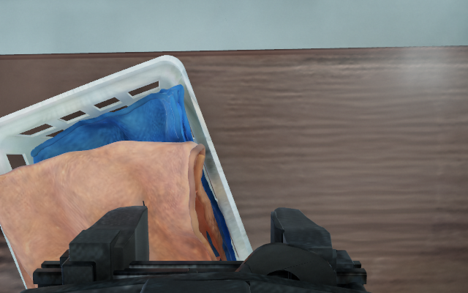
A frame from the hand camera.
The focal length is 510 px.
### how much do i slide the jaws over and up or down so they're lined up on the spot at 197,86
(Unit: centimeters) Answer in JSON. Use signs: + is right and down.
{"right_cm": -1.1, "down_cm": -5.7}

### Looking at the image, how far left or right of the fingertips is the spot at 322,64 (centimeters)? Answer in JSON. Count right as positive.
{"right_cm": 5.8}

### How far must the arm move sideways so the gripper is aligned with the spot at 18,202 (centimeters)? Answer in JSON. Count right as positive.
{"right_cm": -8.3}

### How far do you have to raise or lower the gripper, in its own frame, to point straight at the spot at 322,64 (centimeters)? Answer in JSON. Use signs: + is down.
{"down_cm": -6.9}

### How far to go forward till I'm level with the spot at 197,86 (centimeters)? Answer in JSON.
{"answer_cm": 9.4}

